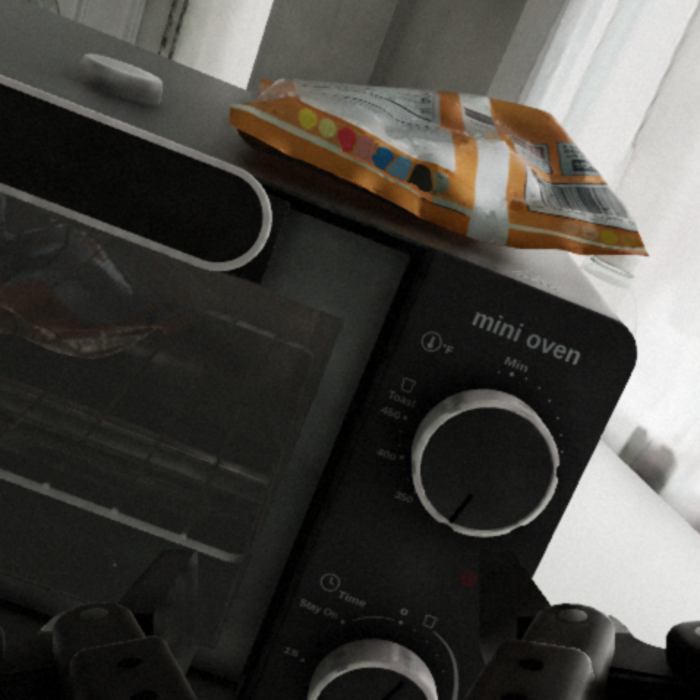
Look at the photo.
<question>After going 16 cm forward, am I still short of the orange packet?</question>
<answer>No.</answer>
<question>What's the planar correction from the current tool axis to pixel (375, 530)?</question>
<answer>1.1 cm right, 1.0 cm down.</answer>
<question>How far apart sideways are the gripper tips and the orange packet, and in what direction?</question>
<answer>3.8 cm right.</answer>
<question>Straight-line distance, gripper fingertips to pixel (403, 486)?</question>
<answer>7.8 cm.</answer>
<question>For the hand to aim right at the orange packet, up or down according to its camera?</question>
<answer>Up.</answer>
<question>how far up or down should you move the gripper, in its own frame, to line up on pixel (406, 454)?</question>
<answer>1.5 cm up.</answer>
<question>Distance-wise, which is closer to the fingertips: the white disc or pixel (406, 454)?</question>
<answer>Pixel (406, 454).</answer>
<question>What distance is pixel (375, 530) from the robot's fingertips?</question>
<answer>7.9 cm.</answer>
